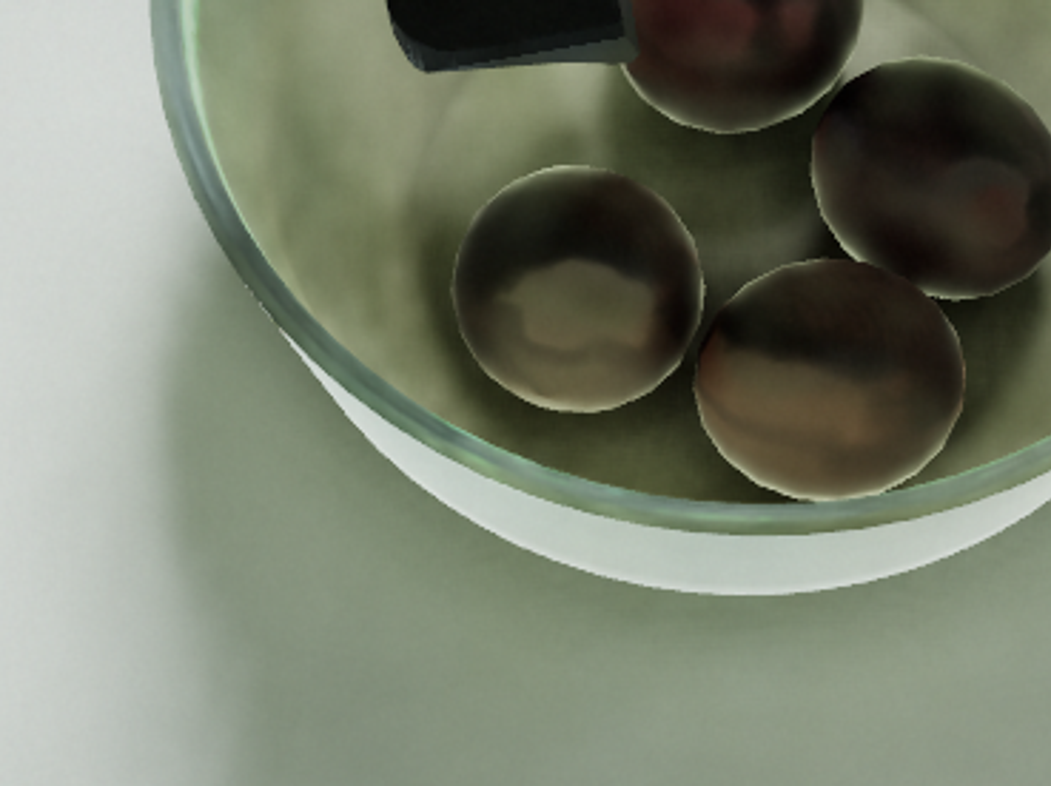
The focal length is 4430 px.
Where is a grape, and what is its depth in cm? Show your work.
Location: (531, 260)
Endpoints: (466, 233), (689, 345)
Size in pixels = √((689 − 466)² + (345 − 233)²) = 250 px
True size ≈ 2.6 cm
Distance = focal length × true size / size in pixels = 4430 × 2.6 / 250 = 46.1 cm
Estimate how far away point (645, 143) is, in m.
0.49
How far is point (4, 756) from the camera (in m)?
0.46
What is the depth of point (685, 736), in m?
0.47
